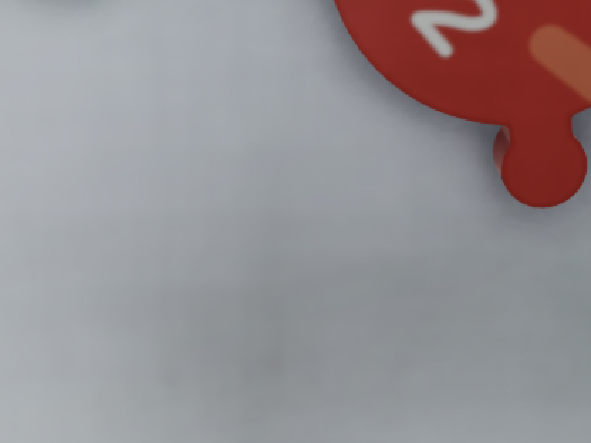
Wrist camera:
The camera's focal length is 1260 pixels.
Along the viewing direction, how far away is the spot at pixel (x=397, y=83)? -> 6.4 inches
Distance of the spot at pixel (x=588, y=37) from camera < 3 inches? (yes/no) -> No
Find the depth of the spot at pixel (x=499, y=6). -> 6.3 inches
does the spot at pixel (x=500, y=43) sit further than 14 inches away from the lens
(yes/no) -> No
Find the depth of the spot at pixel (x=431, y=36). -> 6.3 inches
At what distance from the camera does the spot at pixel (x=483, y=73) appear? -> 6.4 inches
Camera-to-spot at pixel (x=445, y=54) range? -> 6.3 inches
